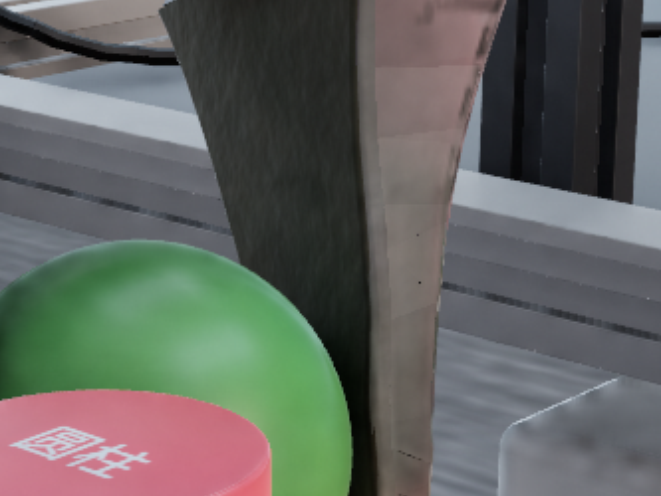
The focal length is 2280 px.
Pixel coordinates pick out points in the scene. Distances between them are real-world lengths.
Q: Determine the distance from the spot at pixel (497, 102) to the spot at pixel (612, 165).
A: Best guess: 1.4 in.
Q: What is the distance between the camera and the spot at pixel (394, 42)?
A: That's 9.4 in.
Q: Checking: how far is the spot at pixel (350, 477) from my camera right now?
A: 9.4 in.
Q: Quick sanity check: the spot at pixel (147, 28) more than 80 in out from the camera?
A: No
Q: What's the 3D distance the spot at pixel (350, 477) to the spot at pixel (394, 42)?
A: approx 1.8 in
